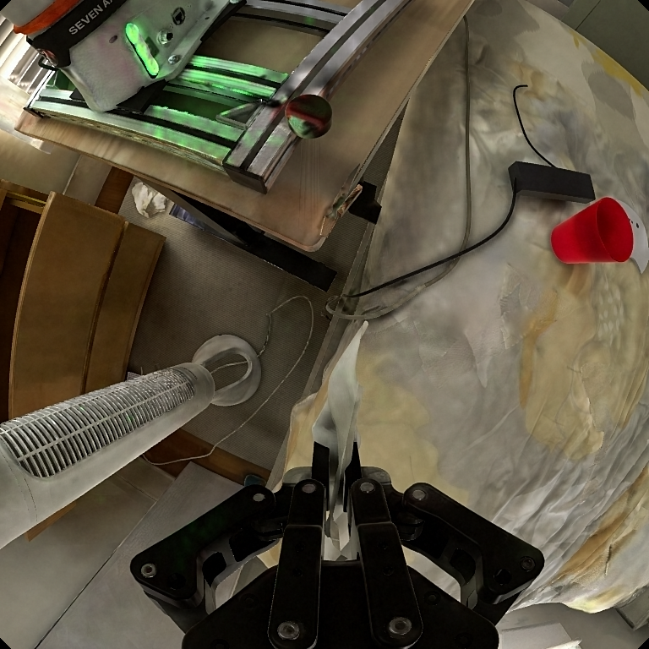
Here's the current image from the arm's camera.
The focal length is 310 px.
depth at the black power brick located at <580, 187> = 31 centimeters
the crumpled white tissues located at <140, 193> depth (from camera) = 103 centimeters
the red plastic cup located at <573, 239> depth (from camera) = 29 centimeters
